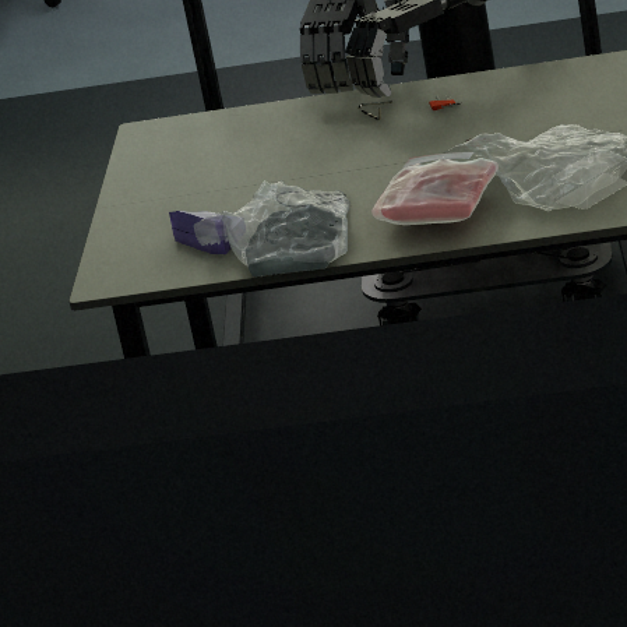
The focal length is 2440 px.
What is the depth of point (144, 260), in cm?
456.5
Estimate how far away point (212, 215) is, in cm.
453.5
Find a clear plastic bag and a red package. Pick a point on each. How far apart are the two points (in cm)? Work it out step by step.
Clear plastic bag: at (268, 232), depth ≈ 445.9 cm
Red package: at (441, 183), depth ≈ 445.9 cm
Difference across the image ≈ 32.8 cm
Depth difference = 445.9 − 445.9 = 0.0 cm
Total distance = √(difference across the image² + depth difference²) = √(32.8² + 0.0²) = 32.8 cm
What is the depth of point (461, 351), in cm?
405.3
